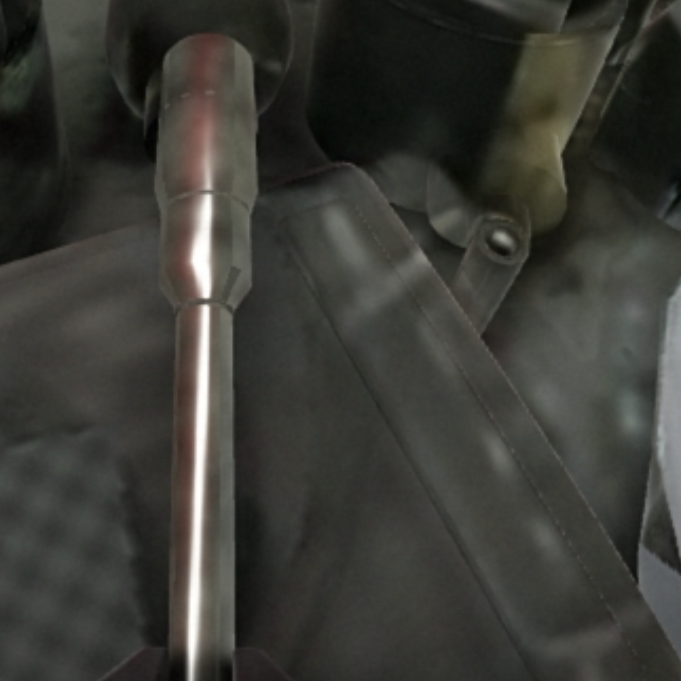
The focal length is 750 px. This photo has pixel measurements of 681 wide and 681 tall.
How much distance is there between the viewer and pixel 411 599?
0.10 m

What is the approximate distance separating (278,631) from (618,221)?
16.3 centimetres

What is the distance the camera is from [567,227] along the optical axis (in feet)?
0.69

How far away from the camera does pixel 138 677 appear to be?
61 millimetres

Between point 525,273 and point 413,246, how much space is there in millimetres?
73

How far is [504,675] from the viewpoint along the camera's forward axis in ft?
0.33

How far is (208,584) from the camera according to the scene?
3.09 inches

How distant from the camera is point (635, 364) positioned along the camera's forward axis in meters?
0.19

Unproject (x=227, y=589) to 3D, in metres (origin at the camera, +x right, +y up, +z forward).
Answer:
(-0.012, -0.028, 0.080)

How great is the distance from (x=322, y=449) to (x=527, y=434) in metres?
0.03

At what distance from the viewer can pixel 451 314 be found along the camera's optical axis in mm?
128

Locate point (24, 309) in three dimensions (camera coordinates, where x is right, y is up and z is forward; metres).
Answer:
(-0.052, 0.004, 0.115)

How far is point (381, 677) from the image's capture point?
9.8 centimetres

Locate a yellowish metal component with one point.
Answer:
(514, 206)

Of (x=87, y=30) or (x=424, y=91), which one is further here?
(x=87, y=30)

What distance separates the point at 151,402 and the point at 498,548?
0.184 ft
